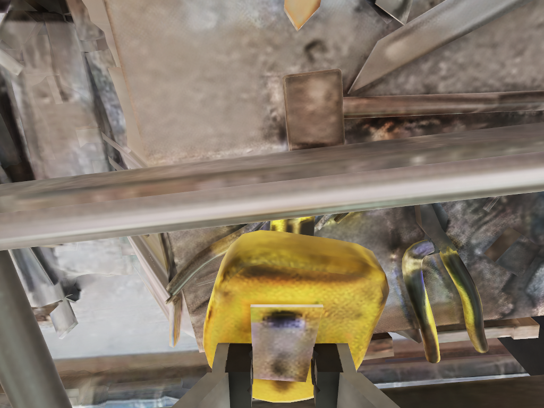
Seen from the camera, the long grey metal bar at pixel (522,145) lies at a depth of 7.8 inches.
The z-distance from the camera to pixel (366,375) is 39.7 inches.
The z-distance from the camera to the yellow black pliers at pixel (433,217) is 11.4 inches.
Pixel (49,205) sits 8.4 inches from the camera.
Between pixel (454,111) and pixel (126,401), the object deeper in the scene is pixel (126,401).
A straight line from pixel (184,390) to the yellow black pliers at pixel (433,217) would be 38.7 inches long.
